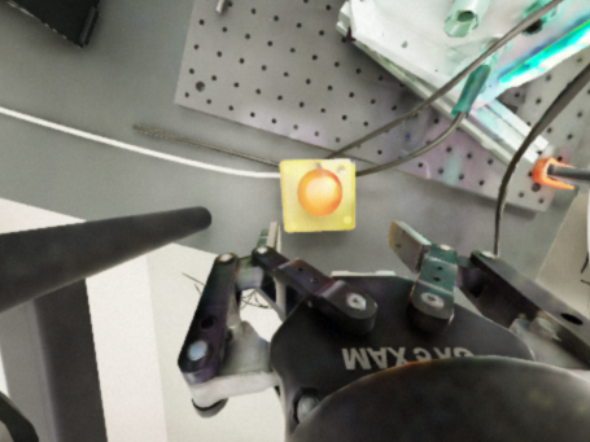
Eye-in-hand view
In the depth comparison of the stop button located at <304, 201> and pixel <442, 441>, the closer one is pixel <442, 441>.
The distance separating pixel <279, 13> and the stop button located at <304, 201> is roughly 21.3 centimetres.
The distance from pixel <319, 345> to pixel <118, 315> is 149.1 centimetres.
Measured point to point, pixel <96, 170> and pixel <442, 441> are 35.4 centimetres apart.
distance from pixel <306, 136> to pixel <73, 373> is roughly 24.8 centimetres
